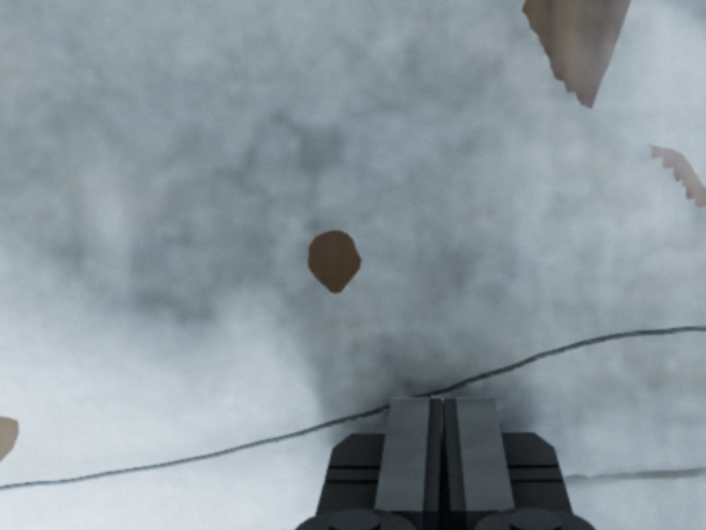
Seen from the camera, pixel (270, 237) lies at a depth of 16 cm.
The camera depth at pixel (106, 289) is 16 cm.
The depth of pixel (674, 525) is 16 cm.
